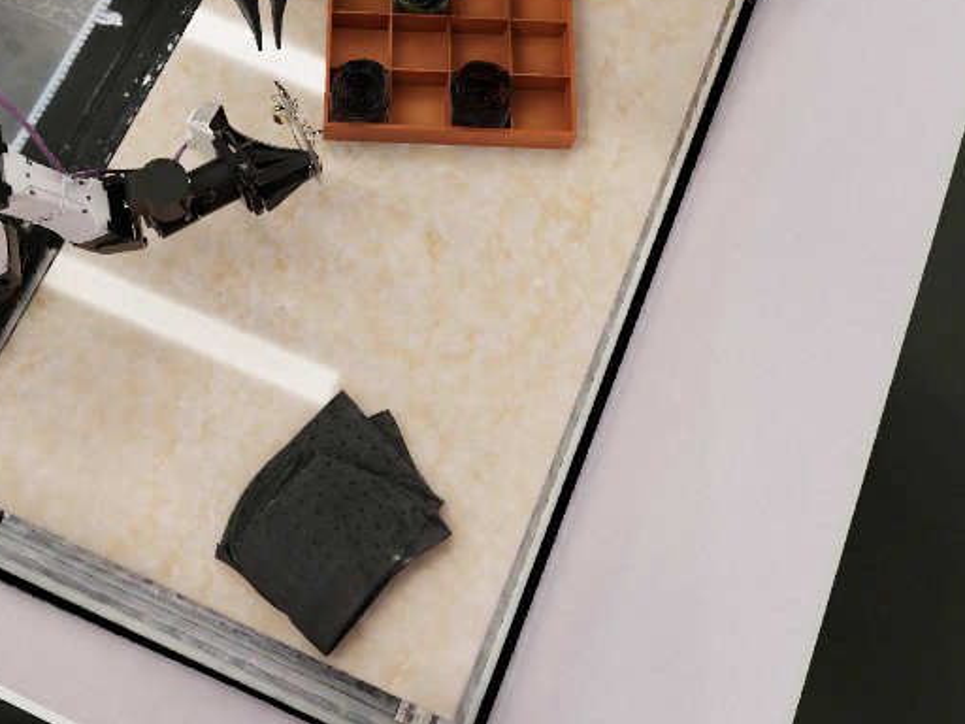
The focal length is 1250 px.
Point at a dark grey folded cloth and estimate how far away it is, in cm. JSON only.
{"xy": [332, 506], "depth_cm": 152.2}
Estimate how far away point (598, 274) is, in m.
1.694
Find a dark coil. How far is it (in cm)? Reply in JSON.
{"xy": [490, 91], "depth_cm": 171.3}
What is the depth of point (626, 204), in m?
1.732
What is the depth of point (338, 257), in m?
1.682
